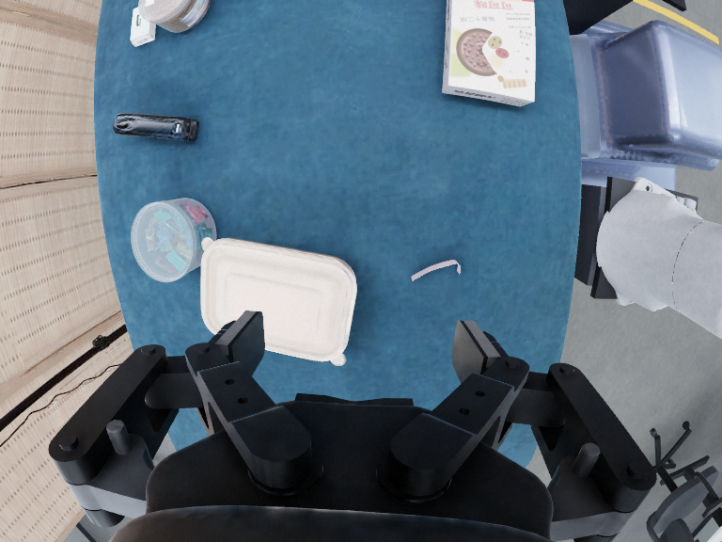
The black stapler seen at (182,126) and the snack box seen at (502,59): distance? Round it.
Roughly 0.38 meters in a straight line.
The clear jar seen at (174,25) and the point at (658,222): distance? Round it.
Roughly 0.65 meters in a straight line.
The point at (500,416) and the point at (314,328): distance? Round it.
Roughly 0.31 meters in a straight line.
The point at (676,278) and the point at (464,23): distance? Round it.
Roughly 0.35 meters in a straight line.
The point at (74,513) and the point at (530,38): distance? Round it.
Roughly 1.46 meters in a straight line.
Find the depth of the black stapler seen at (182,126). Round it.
About 0.35 meters from the camera.
